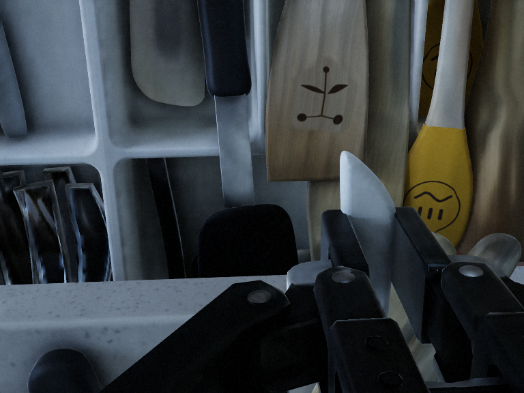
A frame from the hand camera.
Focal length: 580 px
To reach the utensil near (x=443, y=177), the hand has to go right.
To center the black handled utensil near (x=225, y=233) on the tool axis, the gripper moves 4.9 centimetres to the left and 7.7 centimetres down.
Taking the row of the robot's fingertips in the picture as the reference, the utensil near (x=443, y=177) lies above it.
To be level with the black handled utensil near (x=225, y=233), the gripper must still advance 17.2 centimetres.
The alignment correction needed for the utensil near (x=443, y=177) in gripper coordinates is 8.3 centimetres to the right and 4.2 centimetres down.
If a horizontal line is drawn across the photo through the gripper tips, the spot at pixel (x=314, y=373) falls below it.
